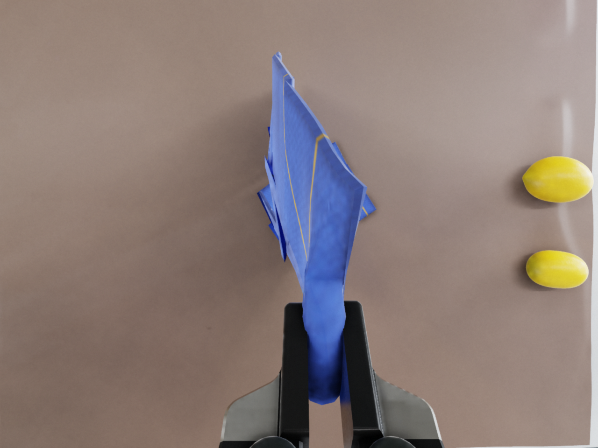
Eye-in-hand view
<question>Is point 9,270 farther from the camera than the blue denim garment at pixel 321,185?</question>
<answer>Yep</answer>
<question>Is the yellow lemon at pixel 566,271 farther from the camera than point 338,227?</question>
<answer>Yep</answer>
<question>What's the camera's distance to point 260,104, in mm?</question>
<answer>I'd say 596 mm.</answer>
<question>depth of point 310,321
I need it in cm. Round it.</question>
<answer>Estimated at 10 cm.</answer>
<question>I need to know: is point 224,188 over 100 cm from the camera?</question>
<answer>Nope</answer>
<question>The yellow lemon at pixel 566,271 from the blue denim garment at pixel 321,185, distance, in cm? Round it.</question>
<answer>Around 60 cm, point to point.</answer>
